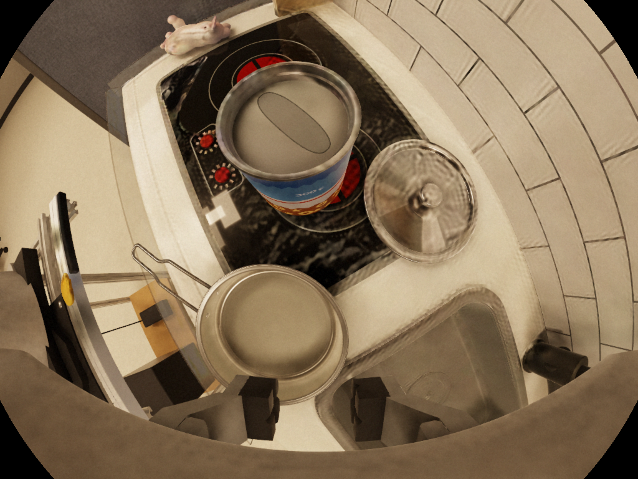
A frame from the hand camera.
The pink plush toy seen at (183, 40) is at a depth of 172 mm.
From the camera's viewpoint, the farther of pixel (564, 183) and pixel (127, 273) is pixel (127, 273).
Relative to the camera, the silver pot lid seen at (412, 173) sits at a depth of 171 mm.
In this photo, of pixel (233, 383) and pixel (319, 338), the one closer to the camera is pixel (233, 383).
